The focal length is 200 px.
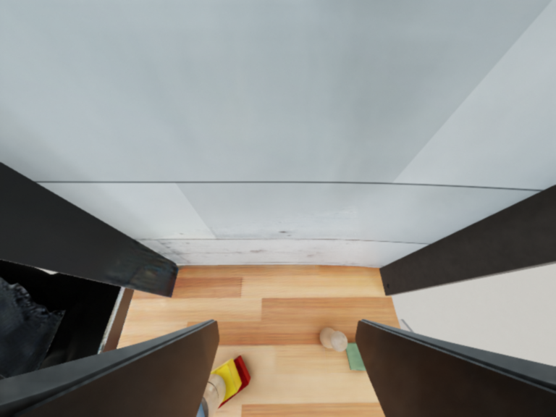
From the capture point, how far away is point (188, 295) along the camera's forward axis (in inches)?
12.14

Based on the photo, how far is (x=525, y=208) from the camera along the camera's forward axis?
0.457 ft

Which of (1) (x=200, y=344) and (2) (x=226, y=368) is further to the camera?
(2) (x=226, y=368)

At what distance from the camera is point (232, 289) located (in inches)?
12.34

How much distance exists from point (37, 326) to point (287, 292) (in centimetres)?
34.3

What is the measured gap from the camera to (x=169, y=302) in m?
0.303

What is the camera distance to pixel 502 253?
0.504 feet

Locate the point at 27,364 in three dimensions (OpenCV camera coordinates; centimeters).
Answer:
(-31.4, 19.6, 25.6)

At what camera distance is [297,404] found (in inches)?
9.93

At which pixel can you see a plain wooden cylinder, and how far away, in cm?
[213,378], 20.4 cm

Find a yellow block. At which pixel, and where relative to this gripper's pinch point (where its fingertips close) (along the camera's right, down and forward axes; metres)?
(231, 384), offset (-0.053, 0.134, 0.129)

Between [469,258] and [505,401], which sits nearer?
[505,401]

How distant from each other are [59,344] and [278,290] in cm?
35.7

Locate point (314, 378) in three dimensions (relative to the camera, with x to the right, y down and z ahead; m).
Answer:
(0.047, 0.221, 0.264)

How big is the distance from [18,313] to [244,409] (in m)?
0.330

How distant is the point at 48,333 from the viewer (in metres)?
0.283

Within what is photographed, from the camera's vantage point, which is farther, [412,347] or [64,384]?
[412,347]

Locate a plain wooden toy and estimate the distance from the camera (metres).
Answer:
(339, 339), 0.234 metres

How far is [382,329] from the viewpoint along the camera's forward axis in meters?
0.064

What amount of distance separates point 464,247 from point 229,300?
289mm
